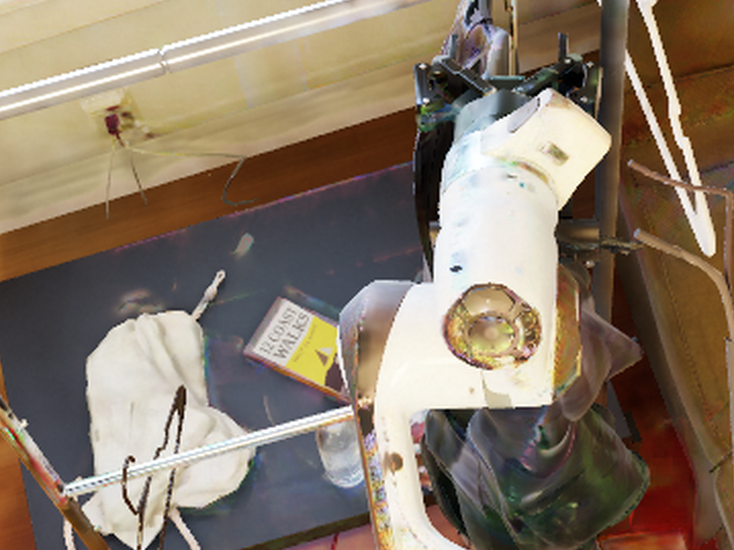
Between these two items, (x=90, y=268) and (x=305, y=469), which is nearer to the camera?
(x=305, y=469)

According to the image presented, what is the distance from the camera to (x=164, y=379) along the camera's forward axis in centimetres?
249.4

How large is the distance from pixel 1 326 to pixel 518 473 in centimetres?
121.0

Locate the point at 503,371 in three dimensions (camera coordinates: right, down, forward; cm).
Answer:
(9.7, 6.8, 117.4)

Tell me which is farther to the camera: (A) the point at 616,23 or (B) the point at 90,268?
(B) the point at 90,268

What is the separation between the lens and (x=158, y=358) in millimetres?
2503

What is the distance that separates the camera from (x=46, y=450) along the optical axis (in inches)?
98.47

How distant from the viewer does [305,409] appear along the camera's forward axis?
2.494 m

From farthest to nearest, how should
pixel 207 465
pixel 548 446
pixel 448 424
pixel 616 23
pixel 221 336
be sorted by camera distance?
pixel 221 336 → pixel 207 465 → pixel 448 424 → pixel 548 446 → pixel 616 23

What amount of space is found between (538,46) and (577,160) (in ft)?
6.694

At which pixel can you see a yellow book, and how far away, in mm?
(303, 358), 2510 mm

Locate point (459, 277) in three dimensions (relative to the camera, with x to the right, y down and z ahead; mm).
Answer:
(63, 2, 1141)

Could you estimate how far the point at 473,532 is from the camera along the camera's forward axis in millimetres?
2002

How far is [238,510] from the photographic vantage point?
2428 mm

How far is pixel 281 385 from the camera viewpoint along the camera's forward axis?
251.6 cm

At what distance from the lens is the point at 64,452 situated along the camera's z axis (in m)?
2.497

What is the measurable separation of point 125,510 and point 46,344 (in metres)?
0.330

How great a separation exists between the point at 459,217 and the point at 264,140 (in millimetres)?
2067
